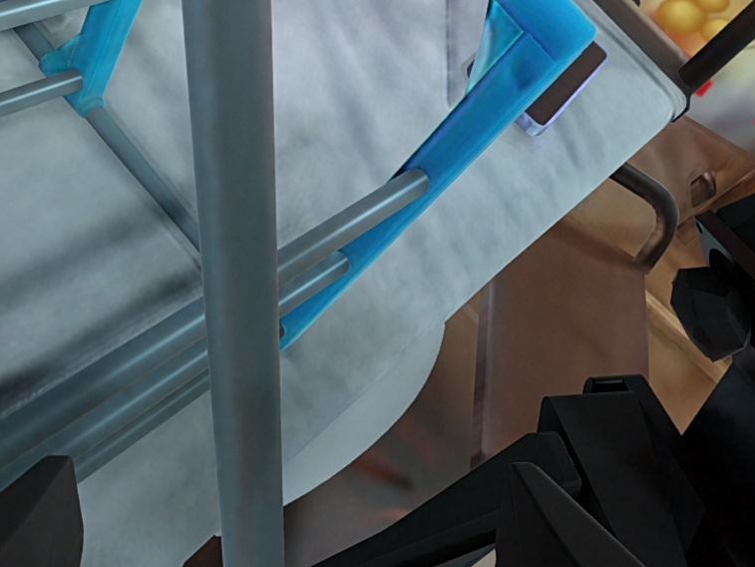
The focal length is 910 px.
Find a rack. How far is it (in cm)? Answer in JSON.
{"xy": [254, 541], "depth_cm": 17.6}
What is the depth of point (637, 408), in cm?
21.9
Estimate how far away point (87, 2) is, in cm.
44.5
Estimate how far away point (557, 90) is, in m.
0.727
